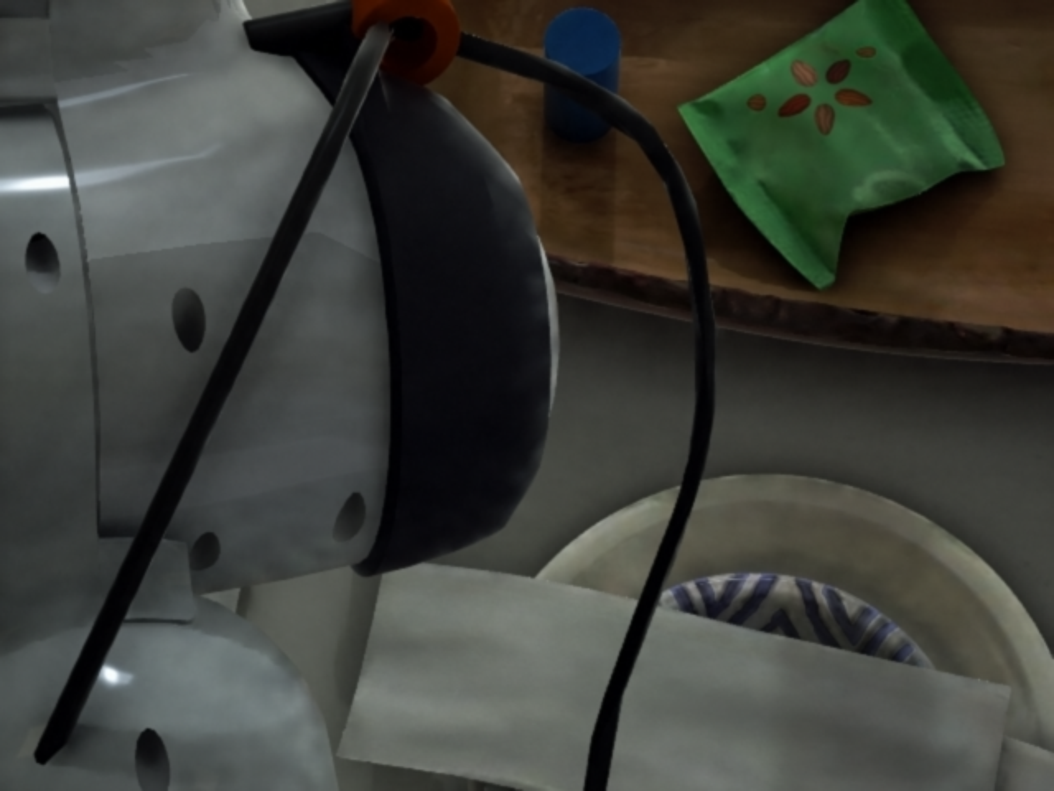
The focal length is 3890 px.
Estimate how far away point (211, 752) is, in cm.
78.4
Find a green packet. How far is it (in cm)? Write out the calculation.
Pixel: (868, 66)
Endpoints: (739, 205), (948, 59)
Size in pixels = sqrt((948 - 739)^2 + (205 - 59)^2) = 255 px
Physical size: about 10.4 cm
Depth = focal length * physical size / size in pixels = 3890 * 10.4 / 255 = 158.7 cm
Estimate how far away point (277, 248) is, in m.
0.780
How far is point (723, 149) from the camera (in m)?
1.508
